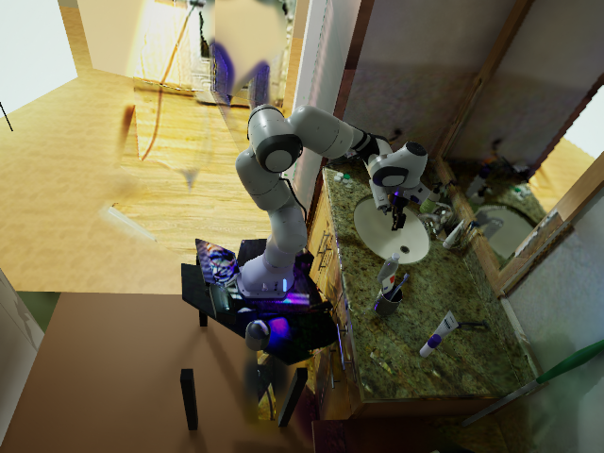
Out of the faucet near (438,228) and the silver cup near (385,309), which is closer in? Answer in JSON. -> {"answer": "silver cup"}
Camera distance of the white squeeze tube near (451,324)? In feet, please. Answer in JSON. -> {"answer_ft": 4.2}
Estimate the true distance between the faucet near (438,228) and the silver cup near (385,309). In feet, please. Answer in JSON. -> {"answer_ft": 1.9}
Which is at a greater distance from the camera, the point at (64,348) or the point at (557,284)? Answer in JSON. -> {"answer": "point at (64,348)"}
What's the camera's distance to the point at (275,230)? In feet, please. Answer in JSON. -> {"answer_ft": 4.0}
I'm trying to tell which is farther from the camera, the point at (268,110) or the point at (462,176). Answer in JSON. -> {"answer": "point at (462,176)"}
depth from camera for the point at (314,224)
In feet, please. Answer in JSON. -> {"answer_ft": 7.2}
